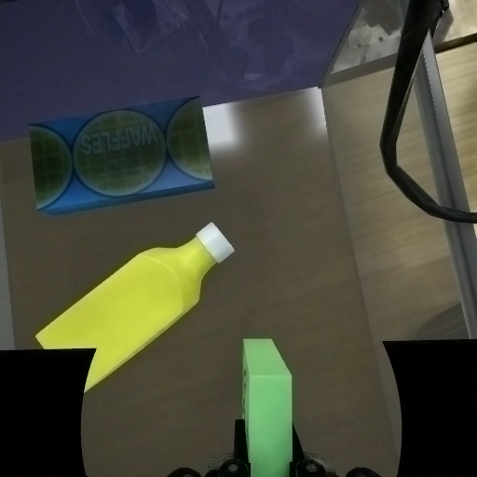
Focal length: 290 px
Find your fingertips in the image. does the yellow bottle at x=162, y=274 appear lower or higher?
higher
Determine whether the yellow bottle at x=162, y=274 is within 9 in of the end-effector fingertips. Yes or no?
yes
